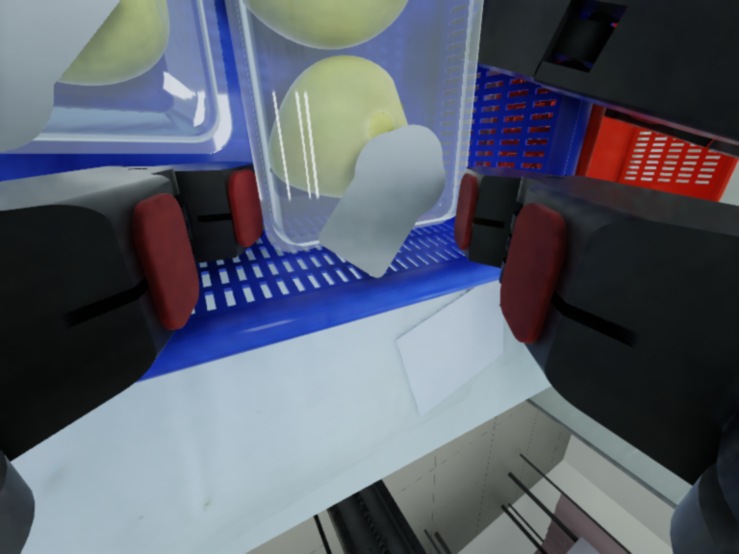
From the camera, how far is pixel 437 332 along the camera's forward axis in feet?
1.15

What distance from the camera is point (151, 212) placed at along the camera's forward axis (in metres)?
0.07

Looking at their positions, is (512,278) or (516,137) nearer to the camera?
(512,278)

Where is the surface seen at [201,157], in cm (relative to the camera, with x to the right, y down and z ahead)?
(-10.0, -7.1, 17.7)

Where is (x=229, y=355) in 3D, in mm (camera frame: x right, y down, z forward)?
(-55, 31, 116)

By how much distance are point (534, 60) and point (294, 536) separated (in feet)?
6.79

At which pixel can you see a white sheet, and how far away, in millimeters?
[473, 319], 380 millimeters

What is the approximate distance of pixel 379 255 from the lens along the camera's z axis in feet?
0.47

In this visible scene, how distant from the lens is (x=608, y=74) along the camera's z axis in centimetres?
13.2

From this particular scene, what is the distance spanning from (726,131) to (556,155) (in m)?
0.07

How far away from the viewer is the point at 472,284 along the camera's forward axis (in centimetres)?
17.5

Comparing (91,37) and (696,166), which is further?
(696,166)

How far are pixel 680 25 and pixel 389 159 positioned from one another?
122 mm

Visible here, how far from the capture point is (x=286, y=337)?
125mm

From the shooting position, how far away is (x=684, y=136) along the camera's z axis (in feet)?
0.68

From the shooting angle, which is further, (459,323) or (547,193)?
(459,323)

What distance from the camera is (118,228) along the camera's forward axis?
6.0 cm

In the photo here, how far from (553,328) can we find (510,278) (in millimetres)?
24
